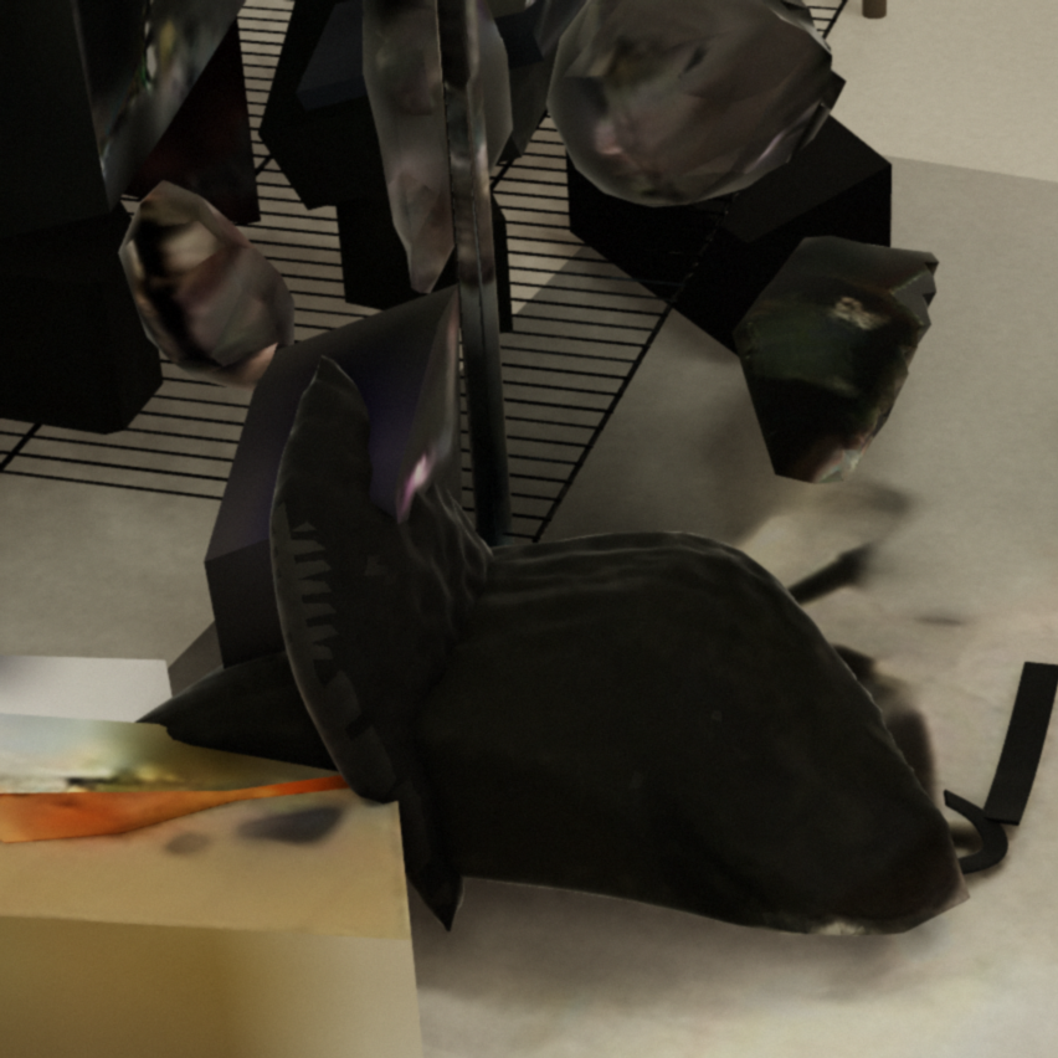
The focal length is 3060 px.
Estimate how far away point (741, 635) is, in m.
1.893
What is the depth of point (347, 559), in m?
1.793
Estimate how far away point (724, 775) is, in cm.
183.4
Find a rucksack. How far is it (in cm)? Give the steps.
Location: (540, 738)
Edge pixels: (275, 597), (967, 887)
Apparent span = √((967 - 275)² + (887 - 597)²) = 750 px
Physical span ≈ 45.4 cm
Distance from the camera = focal length × physical span / apparent span = 3060 × 45.4 / 750 = 185.2 cm
